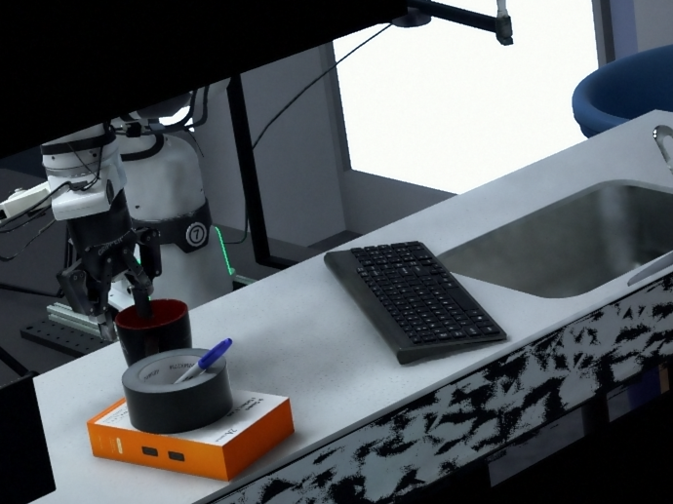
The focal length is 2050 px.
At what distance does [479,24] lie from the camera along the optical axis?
9.145 feet

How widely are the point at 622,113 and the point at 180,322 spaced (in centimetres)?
145.5

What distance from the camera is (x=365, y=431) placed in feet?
6.750

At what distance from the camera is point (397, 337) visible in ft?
7.979

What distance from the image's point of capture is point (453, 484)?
218.3 centimetres

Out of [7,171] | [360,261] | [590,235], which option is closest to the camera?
[360,261]

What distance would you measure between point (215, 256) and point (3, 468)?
46.77 inches

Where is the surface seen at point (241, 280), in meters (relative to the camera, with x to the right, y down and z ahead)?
(-0.141, 0.042, 3.037)

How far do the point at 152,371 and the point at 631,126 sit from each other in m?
1.116

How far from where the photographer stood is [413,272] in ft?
8.691

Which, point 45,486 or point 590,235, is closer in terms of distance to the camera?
point 45,486

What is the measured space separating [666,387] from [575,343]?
42.18 inches

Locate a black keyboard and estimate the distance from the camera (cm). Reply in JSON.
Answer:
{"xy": [413, 283], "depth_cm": 260.0}

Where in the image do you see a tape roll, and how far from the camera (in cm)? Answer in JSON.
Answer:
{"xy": [153, 391], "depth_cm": 220.6}

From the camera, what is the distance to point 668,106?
3.715m

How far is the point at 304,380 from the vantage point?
94.81 inches

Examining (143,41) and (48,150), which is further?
(48,150)

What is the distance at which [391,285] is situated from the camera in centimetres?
259.6

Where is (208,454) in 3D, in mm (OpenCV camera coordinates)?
(-137, 217, 2189)
